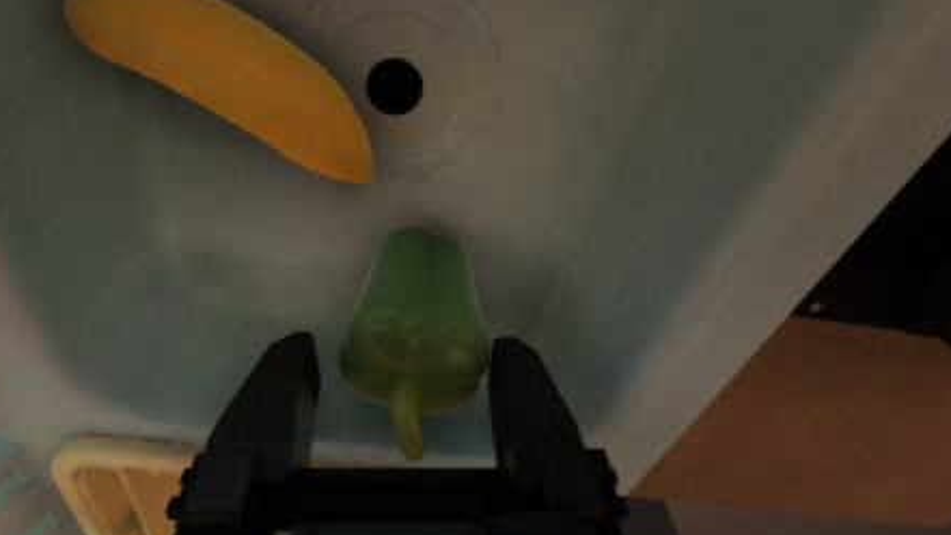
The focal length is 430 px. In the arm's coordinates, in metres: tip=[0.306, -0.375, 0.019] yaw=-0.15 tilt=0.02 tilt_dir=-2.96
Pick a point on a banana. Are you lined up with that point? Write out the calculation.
Banana: at (203, 67)
Spot straight below the gripper: (410, 271)
Offset right in the picture ≈ -0.049 m
Offset up in the picture ≈ 0.081 m
Picture right, in the arm's axes = (cos(yaw), sin(yaw)) = (cos(-0.15), sin(-0.15)) = (0.989, -0.149)
Picture up, in the arm's axes = (-sin(yaw), cos(yaw)) = (0.149, 0.989)
Move = offset right × picture right + offset up × picture up = -0.049 × (0.989, -0.149) + 0.081 × (0.149, 0.989) = (-0.036, 0.087) m
Goal = tip + move = (0.306, -0.375) + (-0.036, 0.087) = (0.270, -0.288) m
Length of the move = √((-0.036)² + 0.087²) = 0.094 m
Lined up (within 0.02 m)? 0.094 ≥ 0.02, so no
